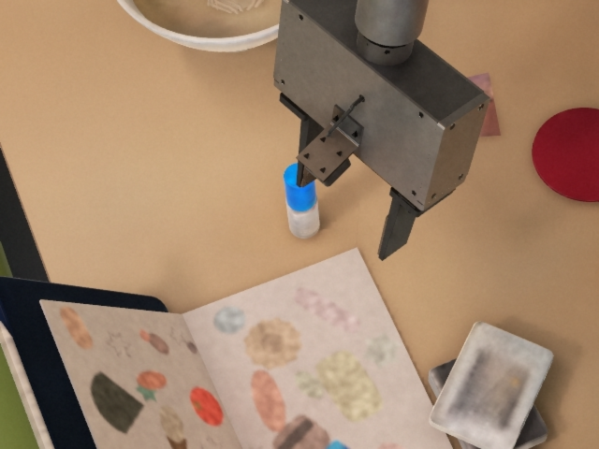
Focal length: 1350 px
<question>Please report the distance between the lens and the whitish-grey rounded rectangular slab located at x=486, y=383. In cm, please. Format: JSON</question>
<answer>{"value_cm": 102.4}</answer>
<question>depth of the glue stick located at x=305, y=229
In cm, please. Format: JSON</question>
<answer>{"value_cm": 111.2}</answer>
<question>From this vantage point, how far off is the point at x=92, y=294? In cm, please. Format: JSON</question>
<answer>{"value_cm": 103.3}</answer>
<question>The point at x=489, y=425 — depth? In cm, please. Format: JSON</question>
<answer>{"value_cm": 100.8}</answer>
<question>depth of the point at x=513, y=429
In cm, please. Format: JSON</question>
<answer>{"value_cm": 100.5}</answer>
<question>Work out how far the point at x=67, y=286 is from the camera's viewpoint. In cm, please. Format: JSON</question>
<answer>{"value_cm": 101.7}</answer>
